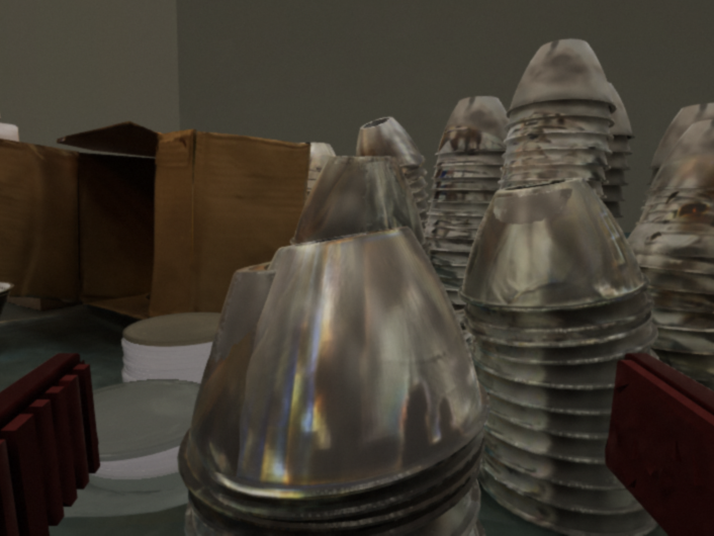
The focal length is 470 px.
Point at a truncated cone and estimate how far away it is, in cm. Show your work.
Pixel: (328, 365)
Opposite edges: (312, 241), (359, 493)
Apparent size = sqrt((359 - 312)^2 + (493 - 241)^2) = 256 px
True size: about 5.0 cm
Distance from the camera = focal length * true size / apparent size = 470 * 5.0 / 256 = 9.2 cm
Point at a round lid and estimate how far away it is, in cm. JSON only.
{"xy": [137, 462], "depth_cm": 19.9}
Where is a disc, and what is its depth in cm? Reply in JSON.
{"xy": [182, 334], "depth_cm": 32.8}
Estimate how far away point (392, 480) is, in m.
0.086
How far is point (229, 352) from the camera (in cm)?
10.7
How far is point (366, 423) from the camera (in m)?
0.089
